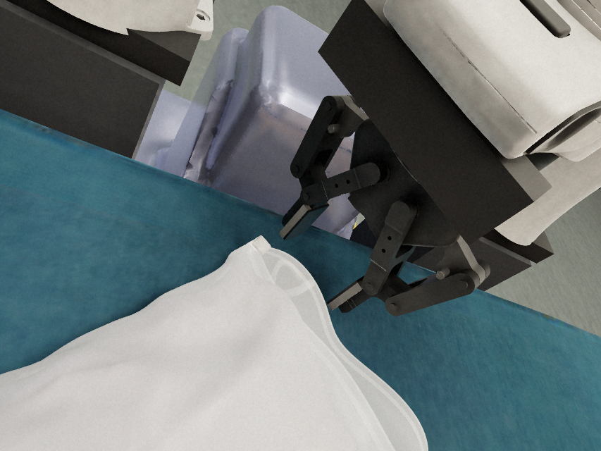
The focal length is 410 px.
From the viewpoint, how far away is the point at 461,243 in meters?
0.215

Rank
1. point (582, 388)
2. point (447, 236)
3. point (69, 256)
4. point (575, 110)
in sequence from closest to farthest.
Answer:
point (575, 110) < point (447, 236) < point (69, 256) < point (582, 388)

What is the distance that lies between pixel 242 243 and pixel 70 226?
4.24 inches

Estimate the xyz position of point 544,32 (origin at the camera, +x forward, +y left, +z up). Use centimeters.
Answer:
(11.5, -7.0, 5.6)

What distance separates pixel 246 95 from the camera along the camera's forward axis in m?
0.422

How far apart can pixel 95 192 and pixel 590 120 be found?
0.260 metres

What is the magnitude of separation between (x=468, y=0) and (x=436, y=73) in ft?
0.066

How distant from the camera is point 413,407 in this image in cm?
30.1

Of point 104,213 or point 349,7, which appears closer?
point 349,7

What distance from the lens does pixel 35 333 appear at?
20.6 cm

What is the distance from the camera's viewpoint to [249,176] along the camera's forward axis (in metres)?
0.475

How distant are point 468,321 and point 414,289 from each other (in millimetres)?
202

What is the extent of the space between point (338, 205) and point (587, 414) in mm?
353

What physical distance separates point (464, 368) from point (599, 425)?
7.80 inches

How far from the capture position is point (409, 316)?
0.353 m

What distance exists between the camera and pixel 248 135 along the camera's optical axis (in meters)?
0.432

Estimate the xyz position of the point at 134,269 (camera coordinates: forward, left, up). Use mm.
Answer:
(249, 98, -26)

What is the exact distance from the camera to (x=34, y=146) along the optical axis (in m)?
0.259

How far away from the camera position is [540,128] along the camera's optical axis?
0.105 m

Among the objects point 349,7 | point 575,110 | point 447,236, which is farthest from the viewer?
point 447,236

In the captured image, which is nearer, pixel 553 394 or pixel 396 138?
pixel 396 138

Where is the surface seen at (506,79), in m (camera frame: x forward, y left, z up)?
(0.106, -0.055, 0.039)

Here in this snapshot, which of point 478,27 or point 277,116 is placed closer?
point 478,27
